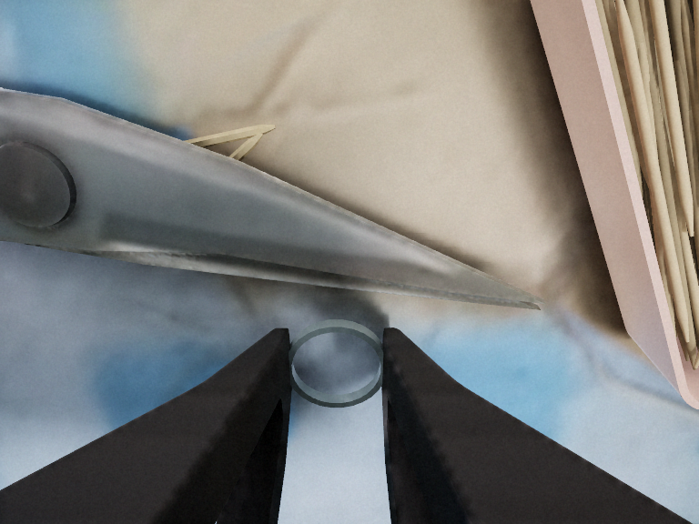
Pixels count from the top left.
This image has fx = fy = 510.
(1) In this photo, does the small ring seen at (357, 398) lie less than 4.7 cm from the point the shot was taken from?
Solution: nope
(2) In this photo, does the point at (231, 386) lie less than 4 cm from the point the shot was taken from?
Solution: nope
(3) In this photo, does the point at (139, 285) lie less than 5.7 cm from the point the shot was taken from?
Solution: nope
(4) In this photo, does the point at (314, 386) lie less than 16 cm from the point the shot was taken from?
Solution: yep
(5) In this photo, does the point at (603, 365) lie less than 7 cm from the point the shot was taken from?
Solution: nope
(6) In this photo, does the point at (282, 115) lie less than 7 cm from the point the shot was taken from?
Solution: nope
